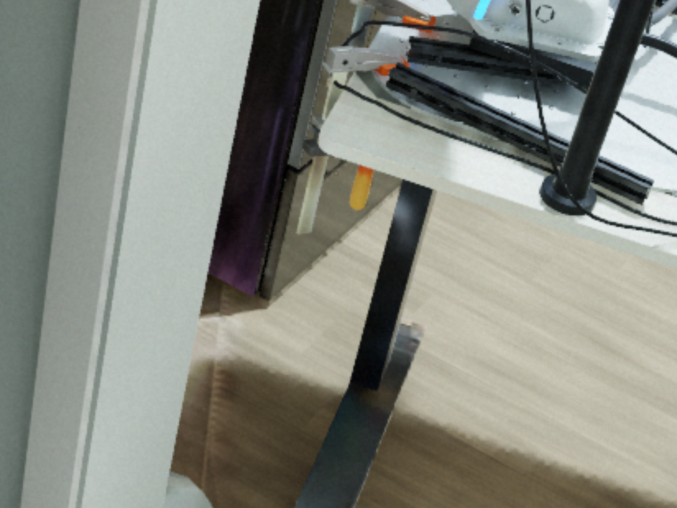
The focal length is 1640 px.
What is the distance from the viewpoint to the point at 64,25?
1308 mm

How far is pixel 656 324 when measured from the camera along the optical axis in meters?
2.975

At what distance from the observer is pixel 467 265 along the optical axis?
300.4 centimetres

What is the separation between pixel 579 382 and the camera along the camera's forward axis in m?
2.805

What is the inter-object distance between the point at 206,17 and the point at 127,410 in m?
0.423

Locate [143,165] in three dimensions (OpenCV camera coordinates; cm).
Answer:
(-15.6, -7.2, 135.9)

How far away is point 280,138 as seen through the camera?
103.01 inches

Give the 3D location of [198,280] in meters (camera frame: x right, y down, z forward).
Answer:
(-0.131, 0.025, 1.577)

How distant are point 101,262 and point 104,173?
88 millimetres

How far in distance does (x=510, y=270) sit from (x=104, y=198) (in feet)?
5.689

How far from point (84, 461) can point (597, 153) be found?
62.8 centimetres

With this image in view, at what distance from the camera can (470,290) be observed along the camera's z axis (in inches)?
116.09

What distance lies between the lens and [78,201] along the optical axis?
1.378m

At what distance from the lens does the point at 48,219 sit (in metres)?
1.421

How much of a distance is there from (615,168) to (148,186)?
648 millimetres

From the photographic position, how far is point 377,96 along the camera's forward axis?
1.901m

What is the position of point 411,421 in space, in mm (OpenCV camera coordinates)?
(118, 271, 2649)

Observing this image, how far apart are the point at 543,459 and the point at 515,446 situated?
5.0cm
